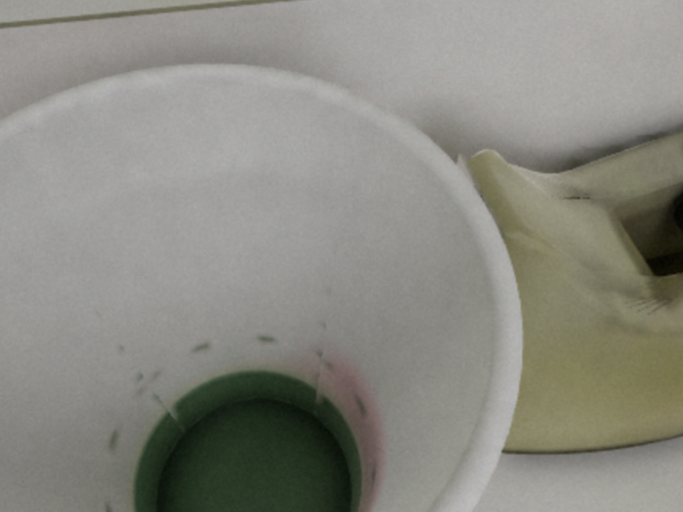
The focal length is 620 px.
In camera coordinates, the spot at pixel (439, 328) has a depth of ten centimetres.
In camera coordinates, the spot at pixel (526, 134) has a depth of seventeen centimetres.
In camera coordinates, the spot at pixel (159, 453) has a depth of sixteen centimetres.
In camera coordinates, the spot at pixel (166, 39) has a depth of thirteen centimetres.
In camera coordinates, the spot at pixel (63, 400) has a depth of twelve centimetres.
